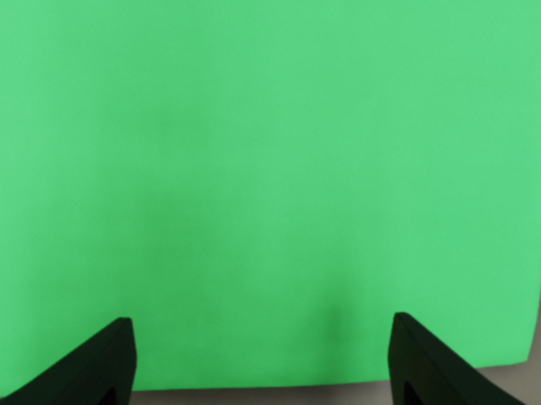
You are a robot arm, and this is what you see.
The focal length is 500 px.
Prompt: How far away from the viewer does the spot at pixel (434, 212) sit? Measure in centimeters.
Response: Depth: 15.5 centimeters.

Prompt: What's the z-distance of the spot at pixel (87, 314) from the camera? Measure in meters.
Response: About 0.162 meters from the camera.

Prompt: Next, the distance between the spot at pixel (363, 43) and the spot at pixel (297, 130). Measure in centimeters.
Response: Around 3.5 centimeters, point to point.

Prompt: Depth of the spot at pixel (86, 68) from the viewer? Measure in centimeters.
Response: It's 16.0 centimeters away.

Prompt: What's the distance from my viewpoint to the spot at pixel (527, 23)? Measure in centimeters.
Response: It's roughly 15.4 centimeters from the lens.

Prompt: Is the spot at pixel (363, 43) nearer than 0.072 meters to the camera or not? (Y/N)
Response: N

